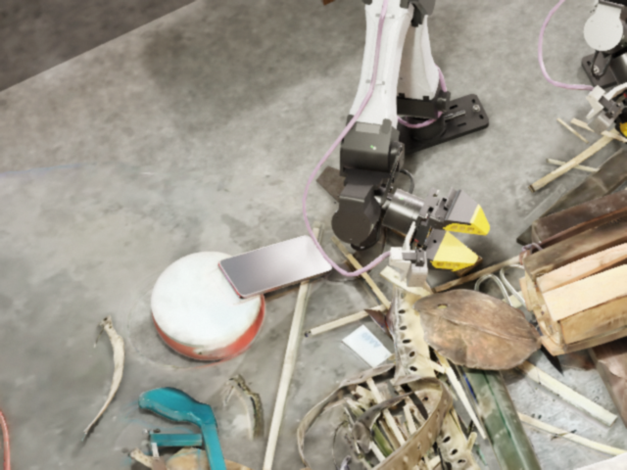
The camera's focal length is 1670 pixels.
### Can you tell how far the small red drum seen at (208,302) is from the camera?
2.6 metres

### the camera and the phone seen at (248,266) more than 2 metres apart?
yes

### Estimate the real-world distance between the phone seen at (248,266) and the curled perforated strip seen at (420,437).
0.4 metres

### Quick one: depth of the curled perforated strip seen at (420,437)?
2.4 metres

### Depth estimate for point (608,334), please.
2.4 metres

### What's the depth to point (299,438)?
2.5 metres

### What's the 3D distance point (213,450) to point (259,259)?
0.3 metres

